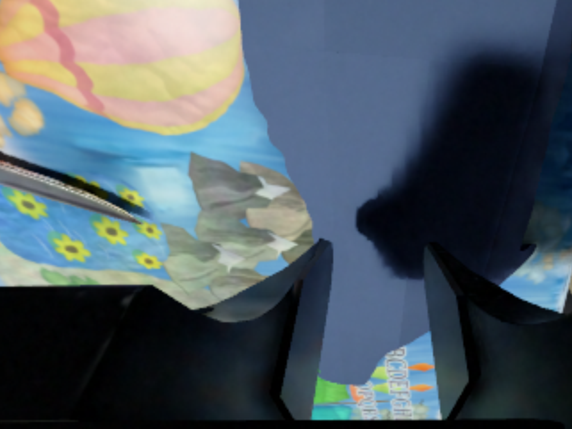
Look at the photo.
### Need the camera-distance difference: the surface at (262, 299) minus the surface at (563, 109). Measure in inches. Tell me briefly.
Around -1.6 in, I think.

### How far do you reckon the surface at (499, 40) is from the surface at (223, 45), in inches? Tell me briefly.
Estimated: 4.4 in.

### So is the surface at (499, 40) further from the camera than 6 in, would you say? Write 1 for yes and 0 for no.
0

